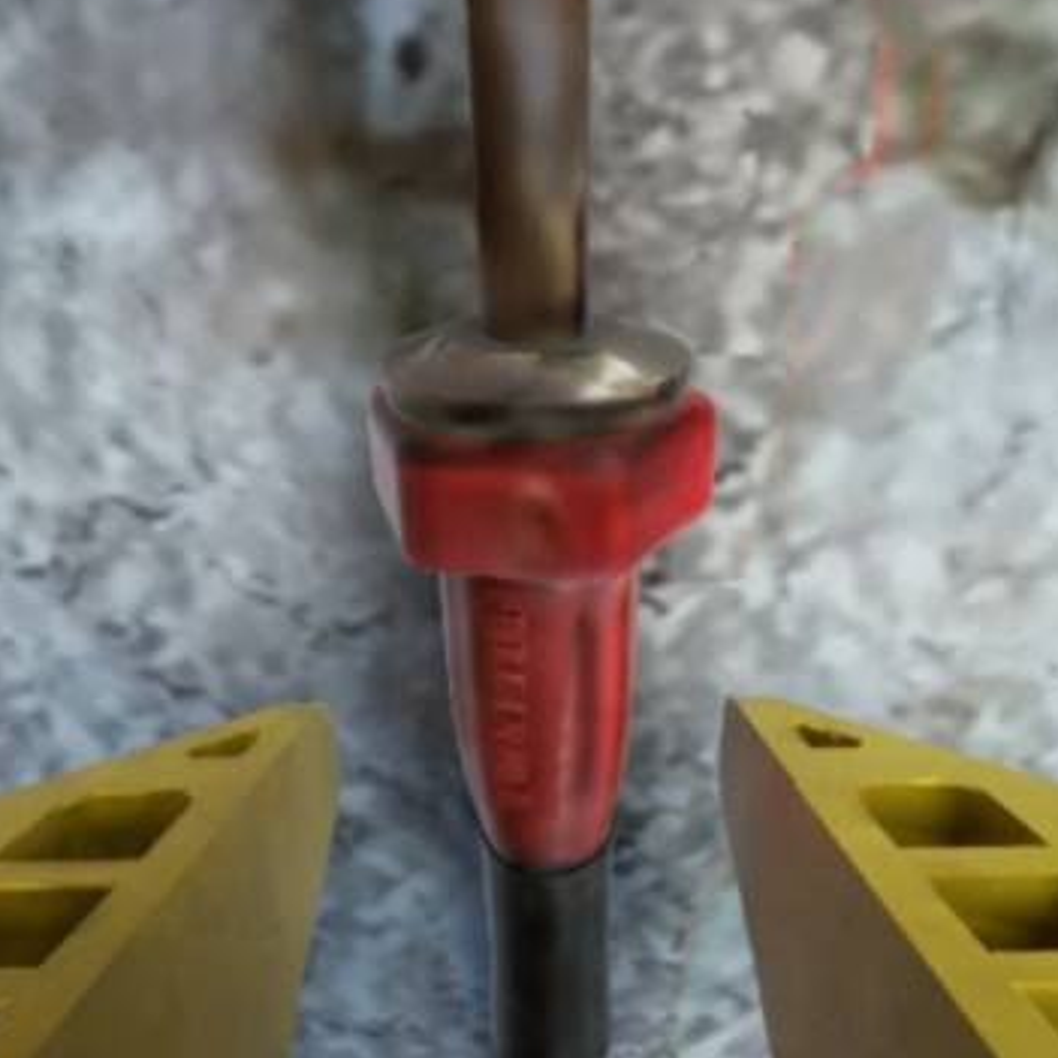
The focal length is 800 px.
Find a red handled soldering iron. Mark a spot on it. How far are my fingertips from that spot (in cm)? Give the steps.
Where the fingertips would meet: at (528, 740), depth ≈ 9.2 cm
Red handled soldering iron: at (507, 453), depth ≈ 6.0 cm
Forward = object depth - fingertip depth = 6.0 - 9.2 = -3.2 cm
Right of the fingertips ≈ -0.1 cm
Down from the fingertips ≈ -3.4 cm
Total distance = √(forward² + right² + down²) = √((-3.2)² + (-0.1)² + (-3.4)²) = 4.7 cm
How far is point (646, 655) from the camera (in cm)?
9.9
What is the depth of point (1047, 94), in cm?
8.2
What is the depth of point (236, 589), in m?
0.10
